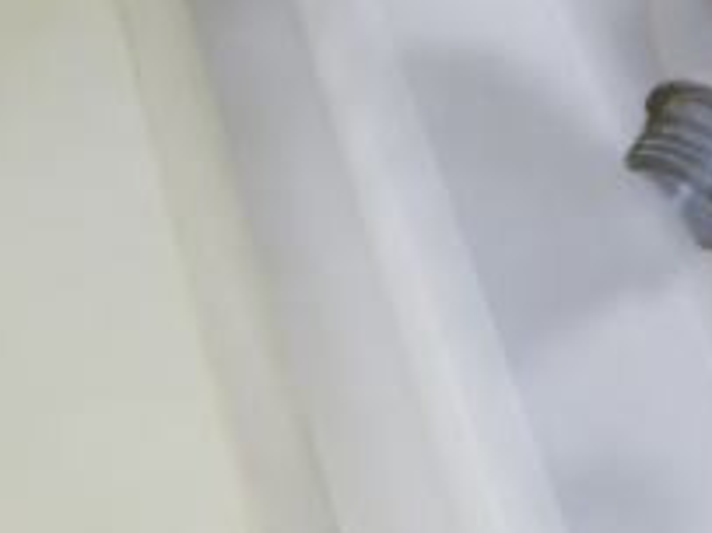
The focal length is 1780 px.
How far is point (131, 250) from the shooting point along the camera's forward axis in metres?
0.162

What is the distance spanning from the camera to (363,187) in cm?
18.7

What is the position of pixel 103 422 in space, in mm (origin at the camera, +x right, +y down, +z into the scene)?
(-21, 13, 152)

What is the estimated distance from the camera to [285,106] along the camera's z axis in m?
0.196

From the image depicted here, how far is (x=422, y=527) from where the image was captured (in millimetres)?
165

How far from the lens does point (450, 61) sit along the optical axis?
23.3 cm

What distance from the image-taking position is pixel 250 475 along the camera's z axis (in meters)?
0.148

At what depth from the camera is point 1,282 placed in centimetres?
16.3

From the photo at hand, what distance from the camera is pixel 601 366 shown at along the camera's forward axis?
218 millimetres

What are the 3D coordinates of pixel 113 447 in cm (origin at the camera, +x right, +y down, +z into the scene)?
(-2.0, 1.5, 15.1)

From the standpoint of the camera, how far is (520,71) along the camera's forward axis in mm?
268
